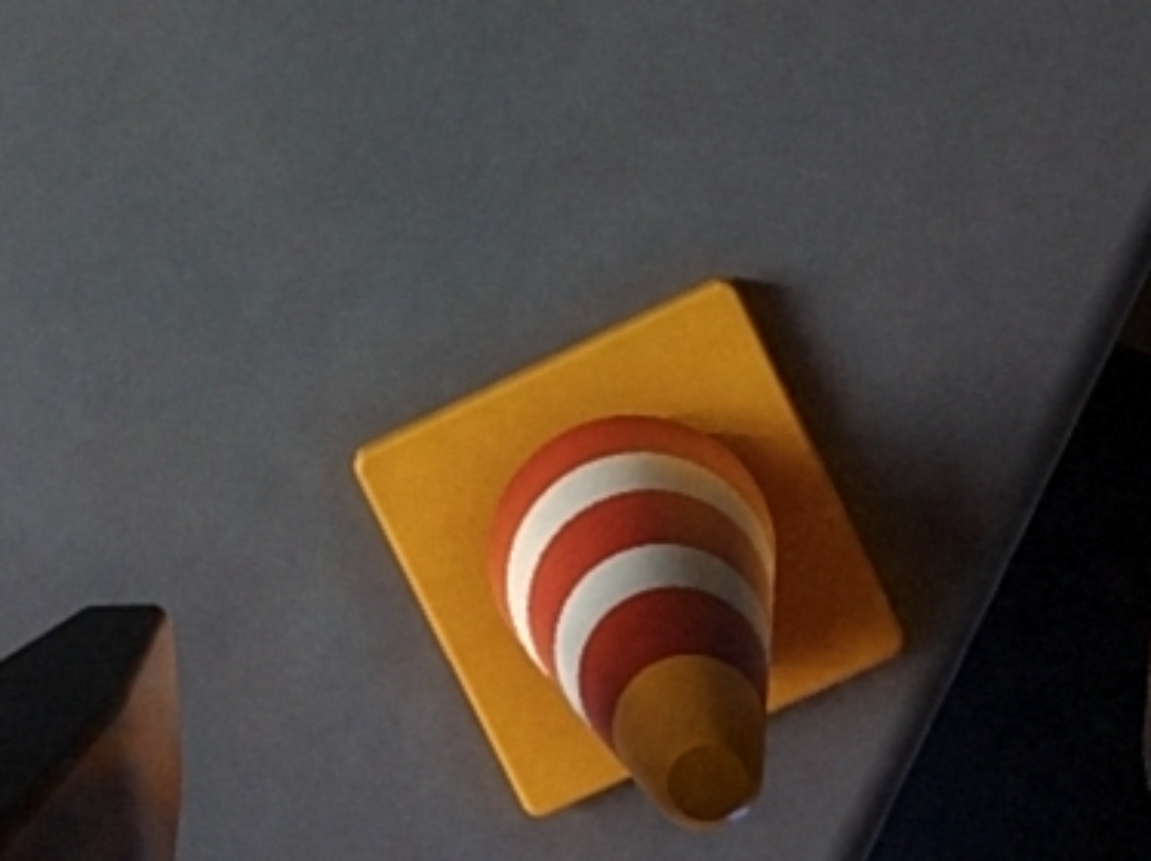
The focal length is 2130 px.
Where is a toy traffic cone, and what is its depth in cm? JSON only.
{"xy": [669, 511], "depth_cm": 12.5}
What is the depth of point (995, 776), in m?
0.684
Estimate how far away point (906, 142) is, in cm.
14.0
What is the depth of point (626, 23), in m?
0.139
